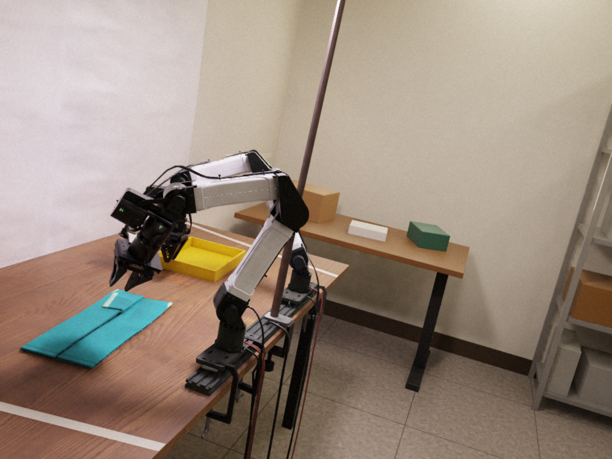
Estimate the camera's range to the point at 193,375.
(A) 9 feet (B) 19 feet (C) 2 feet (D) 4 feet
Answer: (D)
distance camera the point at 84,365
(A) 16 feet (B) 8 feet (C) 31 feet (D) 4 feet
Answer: (D)
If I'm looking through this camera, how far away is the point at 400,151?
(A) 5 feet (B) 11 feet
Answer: (B)
